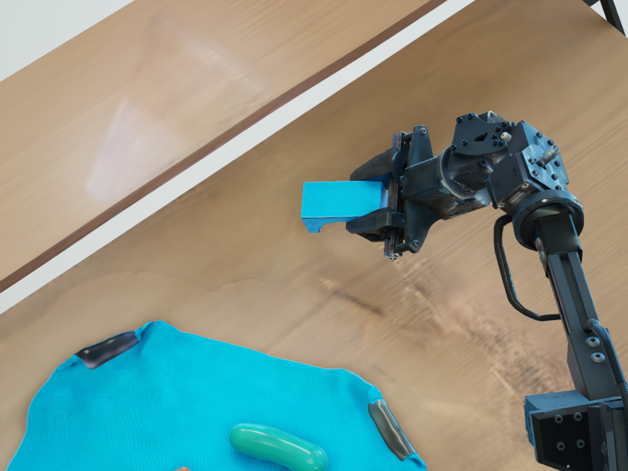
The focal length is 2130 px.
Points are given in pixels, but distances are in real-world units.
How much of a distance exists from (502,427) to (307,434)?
145mm

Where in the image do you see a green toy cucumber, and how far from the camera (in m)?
(239, 436), 1.541 m

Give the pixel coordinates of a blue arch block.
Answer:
[367, 199]

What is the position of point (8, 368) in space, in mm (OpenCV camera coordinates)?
(-229, 100, 1598)

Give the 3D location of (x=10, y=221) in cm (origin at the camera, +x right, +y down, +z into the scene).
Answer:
(-21.6, -1.0, 151.5)

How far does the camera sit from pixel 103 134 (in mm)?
1561

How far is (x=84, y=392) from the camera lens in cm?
158.3

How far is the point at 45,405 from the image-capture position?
1.573m

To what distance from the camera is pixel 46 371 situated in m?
1.596

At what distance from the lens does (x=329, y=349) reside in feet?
5.292

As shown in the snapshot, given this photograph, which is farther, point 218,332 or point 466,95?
point 466,95

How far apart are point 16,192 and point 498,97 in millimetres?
438

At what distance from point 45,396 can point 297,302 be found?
0.681 feet

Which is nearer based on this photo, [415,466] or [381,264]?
[415,466]

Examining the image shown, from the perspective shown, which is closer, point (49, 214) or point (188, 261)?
point (49, 214)

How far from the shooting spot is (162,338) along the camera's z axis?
63.21 inches

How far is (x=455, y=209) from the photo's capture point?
1571 millimetres

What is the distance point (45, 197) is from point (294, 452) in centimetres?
25.6

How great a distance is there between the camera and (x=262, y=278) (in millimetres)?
1649
